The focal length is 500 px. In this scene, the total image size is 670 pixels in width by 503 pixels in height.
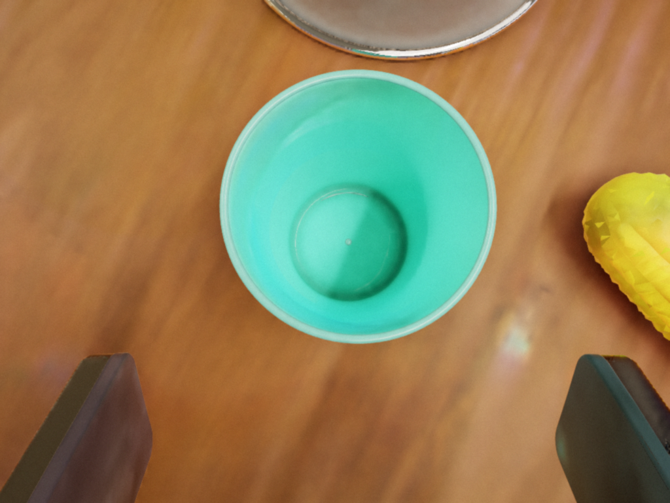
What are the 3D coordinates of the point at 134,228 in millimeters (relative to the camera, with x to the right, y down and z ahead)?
(-63, -7, 158)

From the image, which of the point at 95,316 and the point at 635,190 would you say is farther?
the point at 95,316

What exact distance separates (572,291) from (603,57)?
77 millimetres

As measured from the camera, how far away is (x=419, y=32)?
0.501 feet

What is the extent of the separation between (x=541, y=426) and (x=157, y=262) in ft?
0.421

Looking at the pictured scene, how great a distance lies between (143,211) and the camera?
15.9cm

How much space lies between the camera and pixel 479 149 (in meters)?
0.092

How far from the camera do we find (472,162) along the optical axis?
0.096 m

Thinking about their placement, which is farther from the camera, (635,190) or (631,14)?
(631,14)

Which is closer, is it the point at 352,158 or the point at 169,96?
the point at 352,158

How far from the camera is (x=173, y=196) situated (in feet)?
0.523

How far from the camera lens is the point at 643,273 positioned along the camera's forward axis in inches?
5.23

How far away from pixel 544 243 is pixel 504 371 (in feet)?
0.137

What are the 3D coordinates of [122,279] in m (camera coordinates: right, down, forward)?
(-0.066, 0.009, 0.157)

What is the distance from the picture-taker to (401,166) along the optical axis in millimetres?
128

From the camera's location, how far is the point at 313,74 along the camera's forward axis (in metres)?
0.163

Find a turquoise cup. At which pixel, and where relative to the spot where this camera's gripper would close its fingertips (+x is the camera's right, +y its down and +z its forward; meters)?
[377, 240], offset (0.010, -0.024, 0.068)
